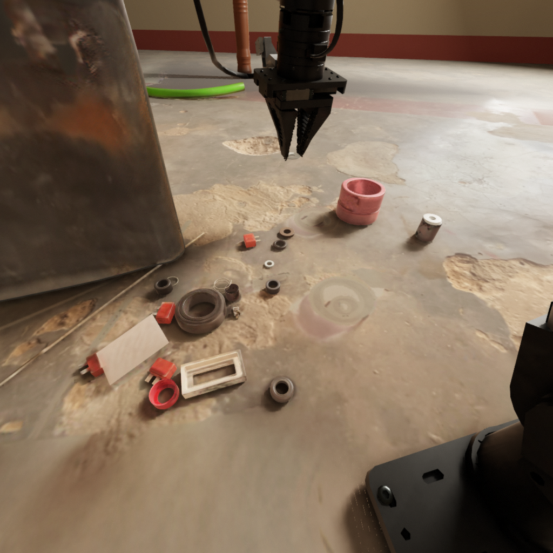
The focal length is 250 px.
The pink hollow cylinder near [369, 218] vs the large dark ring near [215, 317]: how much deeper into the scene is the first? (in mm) 142 millimetres
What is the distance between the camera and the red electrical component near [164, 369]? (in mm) 237 millimetres
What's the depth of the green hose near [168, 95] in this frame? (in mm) 1080 millimetres
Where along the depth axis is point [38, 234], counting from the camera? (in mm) 262 millimetres
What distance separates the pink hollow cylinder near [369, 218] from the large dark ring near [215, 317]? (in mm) 295 millimetres
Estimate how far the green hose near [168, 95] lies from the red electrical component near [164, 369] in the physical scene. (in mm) 1255 millimetres
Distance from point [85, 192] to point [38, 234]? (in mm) 70 millimetres
